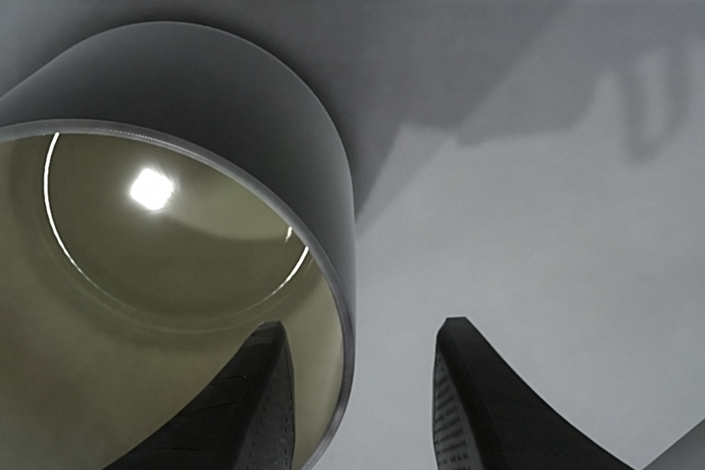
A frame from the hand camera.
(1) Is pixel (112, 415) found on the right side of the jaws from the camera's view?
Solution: Nope.
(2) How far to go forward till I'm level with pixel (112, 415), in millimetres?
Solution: 26
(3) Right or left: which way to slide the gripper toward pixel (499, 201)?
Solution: right
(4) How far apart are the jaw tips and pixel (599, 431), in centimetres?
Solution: 15.5
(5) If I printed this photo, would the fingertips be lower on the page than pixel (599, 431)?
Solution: Nope.
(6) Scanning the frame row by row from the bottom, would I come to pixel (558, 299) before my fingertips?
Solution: Nope.
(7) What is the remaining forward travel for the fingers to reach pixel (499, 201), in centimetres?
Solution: 9.0
